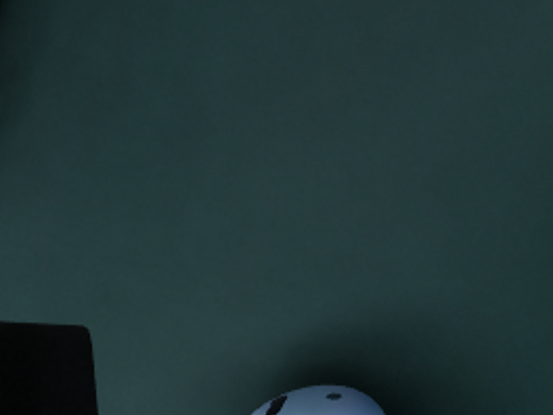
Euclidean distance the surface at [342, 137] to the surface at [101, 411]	8.1cm
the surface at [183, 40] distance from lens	18.8cm
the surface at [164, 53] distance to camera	18.9cm
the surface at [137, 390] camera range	21.0cm
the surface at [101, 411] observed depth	21.3cm
